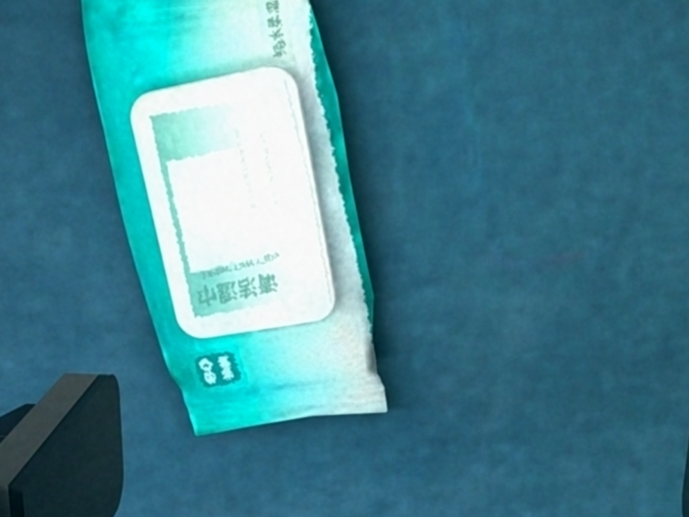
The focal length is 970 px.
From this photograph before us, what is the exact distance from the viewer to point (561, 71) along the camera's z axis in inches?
16.73

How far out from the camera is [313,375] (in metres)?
0.442

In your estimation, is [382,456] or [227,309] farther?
[382,456]

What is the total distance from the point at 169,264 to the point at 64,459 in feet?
0.973

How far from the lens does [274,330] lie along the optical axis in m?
0.427

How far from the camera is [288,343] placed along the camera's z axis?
1.413 feet

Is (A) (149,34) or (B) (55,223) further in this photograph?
(B) (55,223)

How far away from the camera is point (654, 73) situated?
1.385ft

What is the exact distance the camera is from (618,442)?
1.535 feet

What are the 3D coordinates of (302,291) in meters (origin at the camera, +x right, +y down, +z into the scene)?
(-0.018, 0.014, 0.415)

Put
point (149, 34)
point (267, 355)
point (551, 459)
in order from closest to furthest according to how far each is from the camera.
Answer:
1. point (149, 34)
2. point (267, 355)
3. point (551, 459)

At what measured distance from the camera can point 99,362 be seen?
1.565ft

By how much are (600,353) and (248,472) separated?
0.598ft

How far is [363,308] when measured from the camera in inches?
17.25

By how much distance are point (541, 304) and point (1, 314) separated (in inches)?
10.16

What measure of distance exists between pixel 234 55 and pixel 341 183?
2.70 inches

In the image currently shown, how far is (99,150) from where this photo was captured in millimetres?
450

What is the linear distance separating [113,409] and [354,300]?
29.2 cm

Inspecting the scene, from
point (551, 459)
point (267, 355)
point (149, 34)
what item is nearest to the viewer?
point (149, 34)

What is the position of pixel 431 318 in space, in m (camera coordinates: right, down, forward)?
(0.041, 0.029, 0.459)

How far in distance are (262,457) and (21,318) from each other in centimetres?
13.5

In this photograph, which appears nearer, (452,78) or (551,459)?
(452,78)

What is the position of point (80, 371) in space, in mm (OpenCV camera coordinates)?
(-128, 55, 479)
